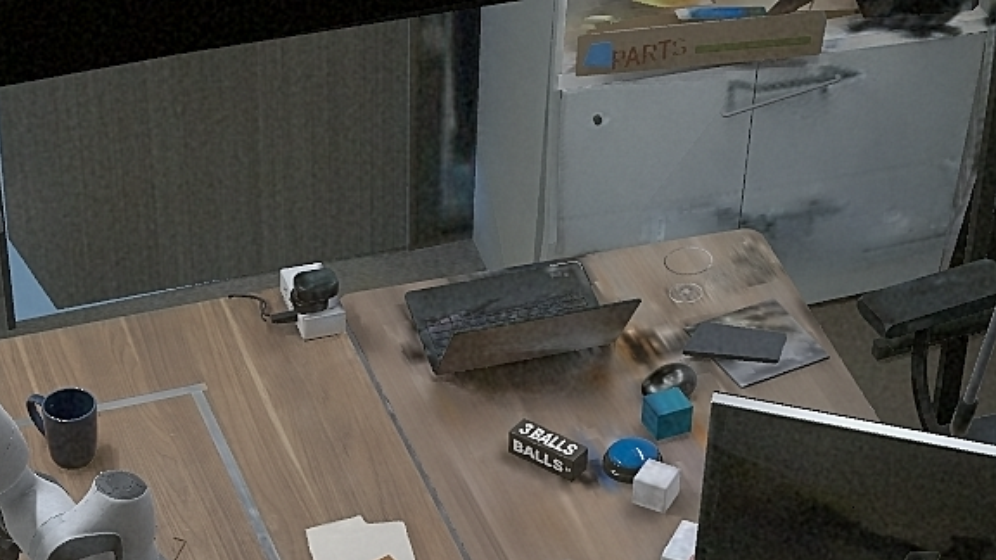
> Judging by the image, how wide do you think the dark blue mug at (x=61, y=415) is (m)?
roughly 0.09 m
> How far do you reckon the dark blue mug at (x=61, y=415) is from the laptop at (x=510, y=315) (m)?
roughly 0.81 m
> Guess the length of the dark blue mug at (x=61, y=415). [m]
roughly 0.13 m
